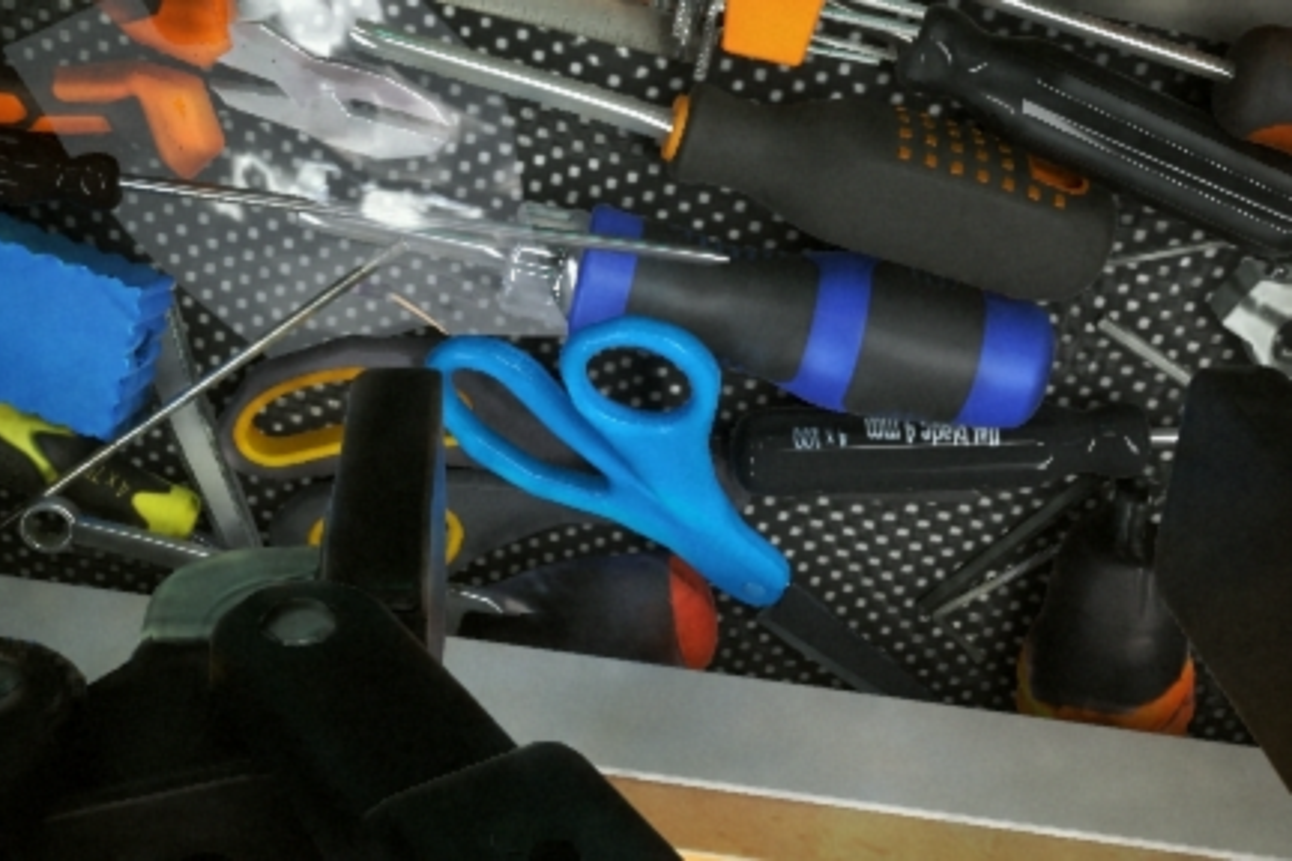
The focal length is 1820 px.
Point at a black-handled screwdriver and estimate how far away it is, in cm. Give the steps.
Pixel: (40, 162)
Opposite edges: (38, 203), (47, 138)
Span in pixels = sqrt((47 - 38)**2 + (203 - 138)**2) = 66 px
Physical span ~ 1.5 cm
Depth = focal length * physical span / span in pixels = 1820 * 1.5 / 66 = 41.4 cm
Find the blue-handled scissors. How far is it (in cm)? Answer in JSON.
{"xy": [650, 461], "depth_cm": 45.0}
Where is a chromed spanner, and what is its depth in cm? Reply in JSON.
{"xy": [142, 548], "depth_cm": 46.8}
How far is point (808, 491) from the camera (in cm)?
45.8
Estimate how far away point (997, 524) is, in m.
0.49
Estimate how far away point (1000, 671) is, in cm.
51.4
